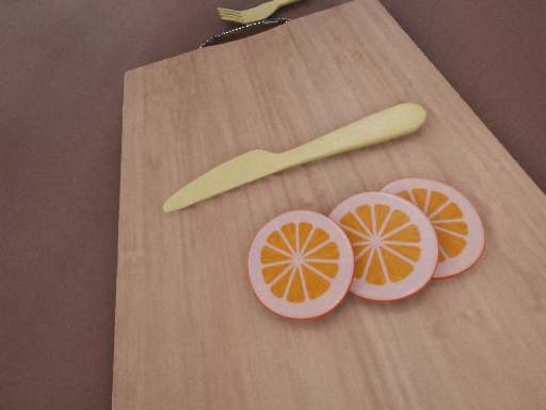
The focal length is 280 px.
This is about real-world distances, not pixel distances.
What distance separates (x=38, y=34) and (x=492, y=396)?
1.788 feet

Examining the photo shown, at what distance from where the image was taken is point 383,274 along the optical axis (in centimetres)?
13.2

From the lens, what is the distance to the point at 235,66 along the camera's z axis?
0.766 ft

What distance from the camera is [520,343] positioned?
0.118 meters

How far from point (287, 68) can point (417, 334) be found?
0.653 ft

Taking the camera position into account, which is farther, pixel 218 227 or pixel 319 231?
pixel 218 227

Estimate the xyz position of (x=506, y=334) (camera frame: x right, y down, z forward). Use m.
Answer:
(0.100, 0.055, 0.120)

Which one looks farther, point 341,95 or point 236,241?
point 341,95

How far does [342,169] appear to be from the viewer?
17.1 centimetres

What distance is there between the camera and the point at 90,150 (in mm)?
243

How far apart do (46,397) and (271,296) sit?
141mm

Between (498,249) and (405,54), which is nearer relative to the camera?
(498,249)

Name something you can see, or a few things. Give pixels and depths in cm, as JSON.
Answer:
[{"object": "toy fork", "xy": [257, 14], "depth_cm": 29.3}, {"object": "toy knife", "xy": [237, 170], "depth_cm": 17.8}]

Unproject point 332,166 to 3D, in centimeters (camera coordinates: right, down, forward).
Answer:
(3.7, -2.4, 17.3)

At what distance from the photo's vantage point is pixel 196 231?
0.167 metres

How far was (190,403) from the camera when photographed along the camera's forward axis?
0.415ft

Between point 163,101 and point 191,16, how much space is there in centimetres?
16.1

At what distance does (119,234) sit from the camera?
17.4 centimetres
